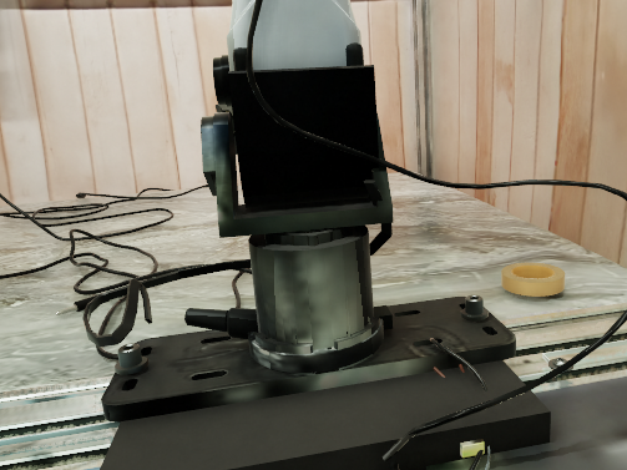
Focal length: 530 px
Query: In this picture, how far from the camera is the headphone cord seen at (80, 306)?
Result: About 42.7 cm.
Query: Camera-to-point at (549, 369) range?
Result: Maybe 27.7 cm.
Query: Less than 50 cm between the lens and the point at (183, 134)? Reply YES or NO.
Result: NO
